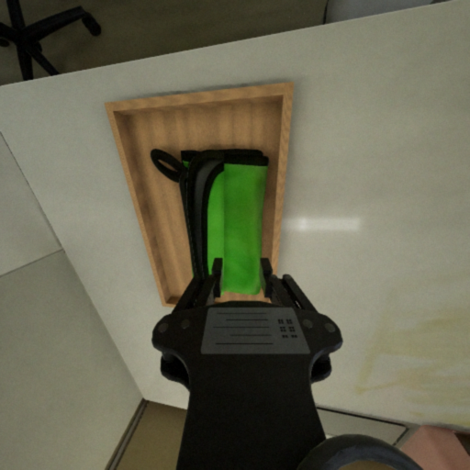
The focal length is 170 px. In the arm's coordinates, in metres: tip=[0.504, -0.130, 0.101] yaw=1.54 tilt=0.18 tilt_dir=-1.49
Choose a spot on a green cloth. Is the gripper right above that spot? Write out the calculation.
Green cloth: at (227, 218)
Where the gripper would land: (249, 233)
Error right in the picture ~ -0.029 m
Error up in the picture ~ 0.017 m
Picture right, in the arm's axes = (cos(yaw), sin(yaw)) = (cos(1.54), sin(1.54)) = (0.031, 1.000)
Picture up, in the arm's axes = (-sin(yaw), cos(yaw)) = (-1.000, 0.031)
Move = error right * picture right + error up * picture up = -0.029 * (0.031, 1.000) + 0.017 * (-1.000, 0.031) = (-0.018, -0.028) m
New position = tip + move = (0.504, -0.130) + (-0.018, -0.028) = (0.486, -0.158) m
Length of the move = sqrt((-0.018)**2 + (-0.028)**2) = 0.033 m
Lined up (within 0.02 m)? 0.033 >= 0.02, so no
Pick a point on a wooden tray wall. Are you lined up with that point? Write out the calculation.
Wooden tray wall: at (141, 105)
Where the gripper would land: (249, 233)
Error right in the picture ~ -0.113 m
Error up in the picture ~ 0.137 m
Picture right, in the arm's axes = (cos(yaw), sin(yaw)) = (cos(1.54), sin(1.54)) = (0.031, 1.000)
Picture up, in the arm's axes = (-sin(yaw), cos(yaw)) = (-1.000, 0.031)
Move = error right * picture right + error up * picture up = -0.113 * (0.031, 1.000) + 0.137 * (-1.000, 0.031) = (-0.141, -0.109) m
New position = tip + move = (0.504, -0.130) + (-0.141, -0.109) = (0.363, -0.239) m
Length of the move = sqrt((-0.141)**2 + (-0.109)**2) = 0.178 m
Lined up (within 0.02 m)? 0.178 >= 0.02, so no
